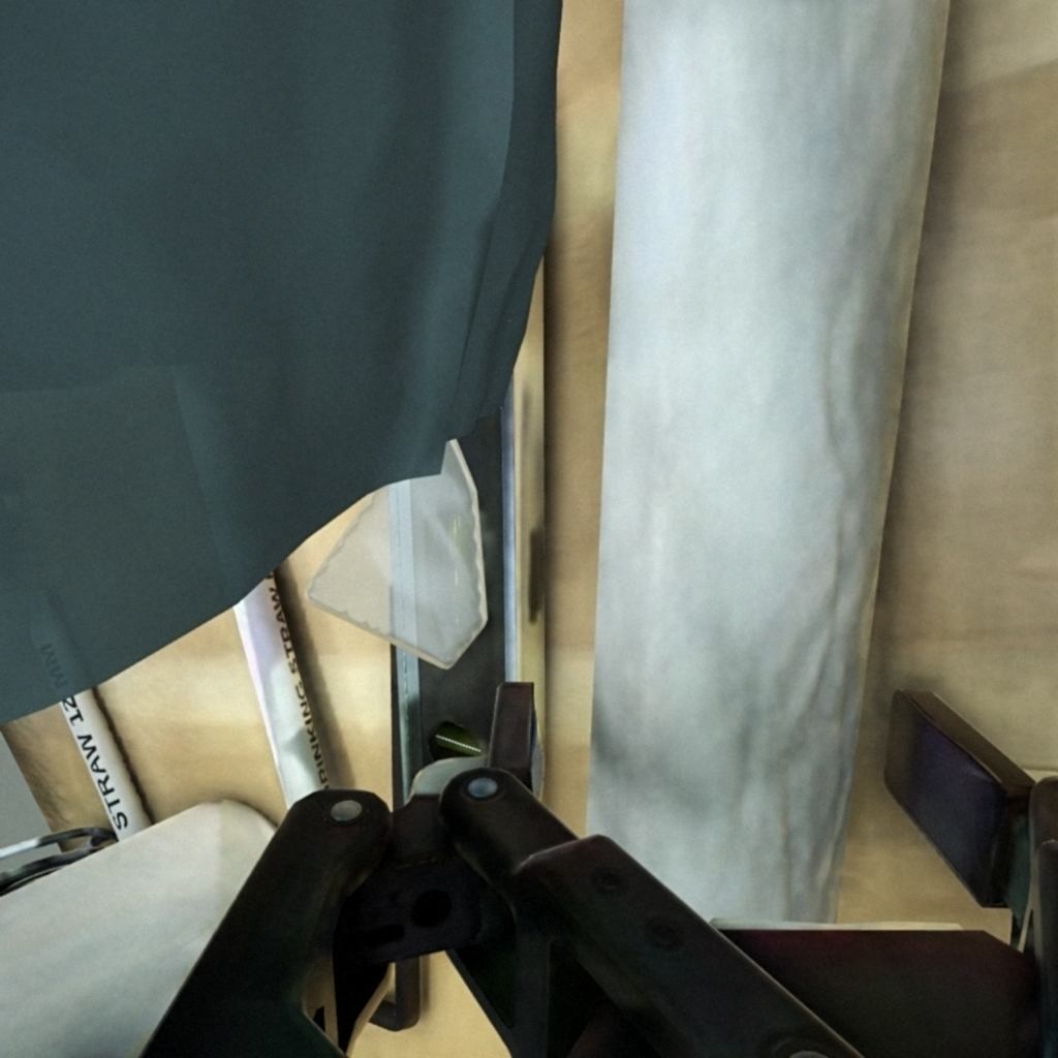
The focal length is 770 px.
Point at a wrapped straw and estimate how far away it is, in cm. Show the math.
Location: (307, 757)
Opposite edges: (258, 696), (302, 684)
Size in the image = sqrt((302 - 258)^2 + (696 - 684)^2) = 46 px
Physical size ≈ 1.5 cm
Depth = focal length * physical size / size in the image = 770 * 1.5 / 46 = 25.1 cm
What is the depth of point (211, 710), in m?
0.296
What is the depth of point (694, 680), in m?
0.134
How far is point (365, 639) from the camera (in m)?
0.247
